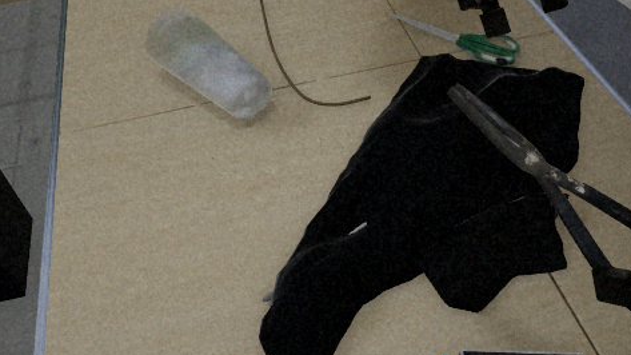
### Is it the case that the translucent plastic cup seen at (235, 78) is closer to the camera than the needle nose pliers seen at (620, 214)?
No.

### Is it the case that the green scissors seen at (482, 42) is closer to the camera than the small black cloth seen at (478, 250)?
No.

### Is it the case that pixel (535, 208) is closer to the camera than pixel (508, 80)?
Yes.

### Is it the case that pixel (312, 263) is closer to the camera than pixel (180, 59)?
Yes.

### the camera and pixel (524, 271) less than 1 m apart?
Yes.

